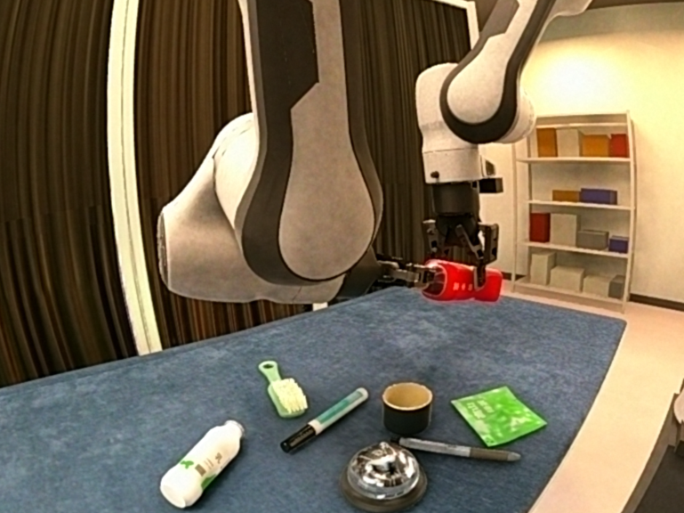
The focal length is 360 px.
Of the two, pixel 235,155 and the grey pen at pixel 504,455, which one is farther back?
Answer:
The grey pen at pixel 504,455.
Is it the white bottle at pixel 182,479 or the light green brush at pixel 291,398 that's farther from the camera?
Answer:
The light green brush.
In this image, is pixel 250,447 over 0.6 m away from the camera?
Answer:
No.
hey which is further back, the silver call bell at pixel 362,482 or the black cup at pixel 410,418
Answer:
The black cup.
